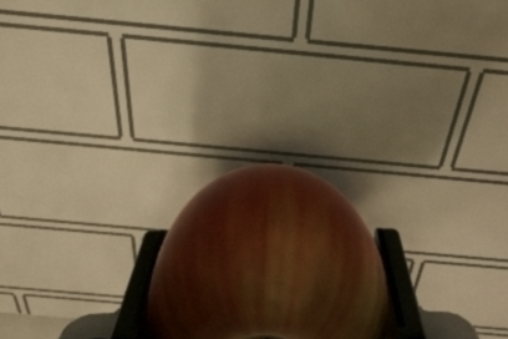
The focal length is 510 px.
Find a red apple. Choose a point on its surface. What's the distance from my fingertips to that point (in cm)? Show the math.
Where the fingertips would meet: pixel (272, 240), depth ≈ 15.5 cm
Red apple: pixel (227, 278), depth ≈ 10.9 cm
Forward = object depth - fingertip depth = 10.9 - 15.5 = -4.6 cm
Right of the fingertips ≈ -0.8 cm
Down from the fingertips ≈ -0.1 cm
Total distance = √(forward² + right² + down²) = √((-4.6)² + (-0.8)² + (-0.1)²) = 4.7 cm
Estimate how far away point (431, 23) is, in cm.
13.3
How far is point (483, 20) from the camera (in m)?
0.132
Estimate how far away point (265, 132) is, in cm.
15.3
